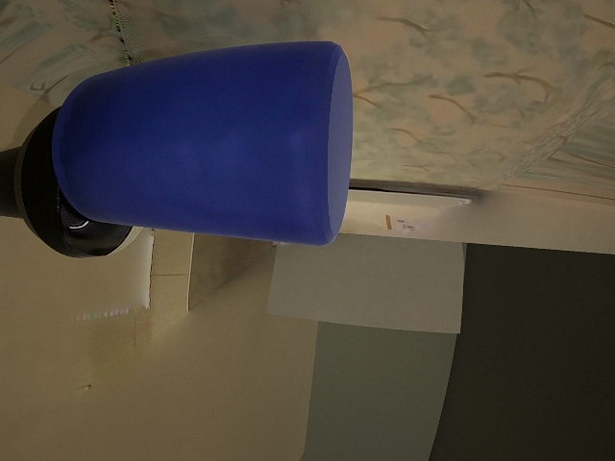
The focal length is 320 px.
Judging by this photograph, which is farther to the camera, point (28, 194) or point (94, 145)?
point (28, 194)

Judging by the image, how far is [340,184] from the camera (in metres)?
0.40

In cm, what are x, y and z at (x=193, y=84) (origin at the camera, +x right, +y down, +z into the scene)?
(-12.1, -15.5, 30.0)

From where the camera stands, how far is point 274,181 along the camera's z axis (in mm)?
297

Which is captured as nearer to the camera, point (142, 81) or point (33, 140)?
point (142, 81)

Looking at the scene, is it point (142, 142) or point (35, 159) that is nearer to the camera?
point (142, 142)

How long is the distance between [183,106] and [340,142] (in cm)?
18.4

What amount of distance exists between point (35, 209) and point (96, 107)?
0.788ft

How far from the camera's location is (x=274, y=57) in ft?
0.96

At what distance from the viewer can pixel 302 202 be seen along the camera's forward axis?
304mm

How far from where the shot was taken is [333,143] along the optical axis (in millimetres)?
319

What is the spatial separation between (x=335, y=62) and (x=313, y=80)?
0.152 ft

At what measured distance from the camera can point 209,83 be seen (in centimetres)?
29.6

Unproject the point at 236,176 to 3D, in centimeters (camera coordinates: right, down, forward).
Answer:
(-6.9, -5.3, 30.3)

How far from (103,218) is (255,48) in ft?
1.10

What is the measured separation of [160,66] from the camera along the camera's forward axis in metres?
0.33

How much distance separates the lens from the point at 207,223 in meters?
0.36
